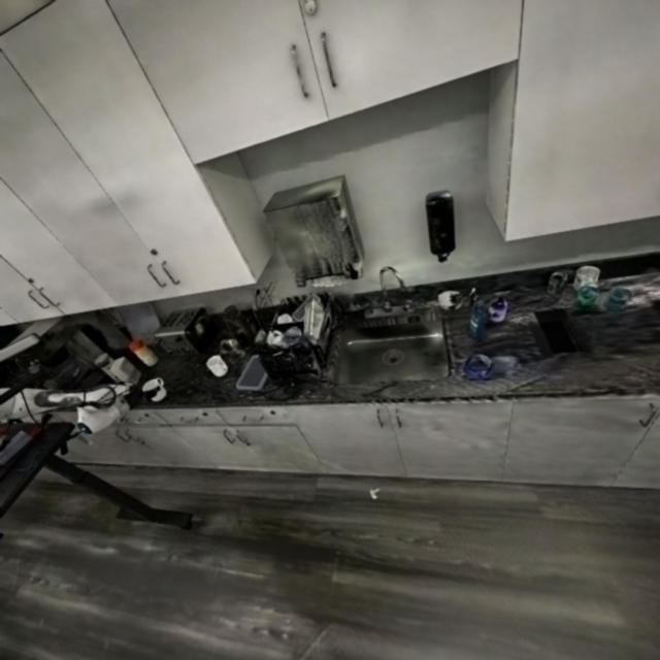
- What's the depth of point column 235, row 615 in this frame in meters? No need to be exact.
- 1.6 meters.
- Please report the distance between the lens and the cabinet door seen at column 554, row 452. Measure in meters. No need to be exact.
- 1.4 meters.
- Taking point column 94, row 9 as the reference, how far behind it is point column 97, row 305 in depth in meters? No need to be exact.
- 0.8 meters.
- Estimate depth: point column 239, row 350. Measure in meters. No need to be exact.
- 1.7 meters.
